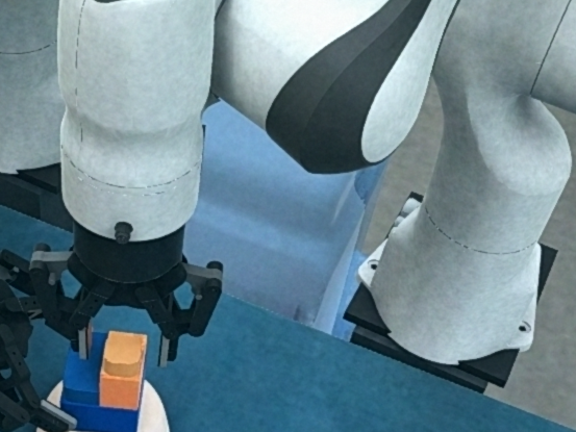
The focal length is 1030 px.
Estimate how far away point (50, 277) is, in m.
0.730
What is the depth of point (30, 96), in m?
1.039
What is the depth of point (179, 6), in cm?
53.1
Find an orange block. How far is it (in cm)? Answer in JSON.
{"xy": [122, 356], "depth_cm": 78.6}
